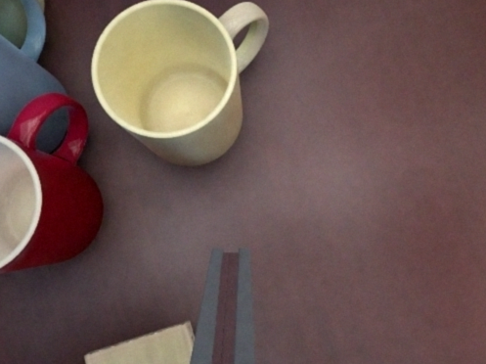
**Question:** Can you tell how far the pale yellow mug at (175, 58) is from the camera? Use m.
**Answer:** approx. 0.300 m

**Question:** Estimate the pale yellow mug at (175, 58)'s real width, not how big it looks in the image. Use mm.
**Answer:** approx. 84 mm

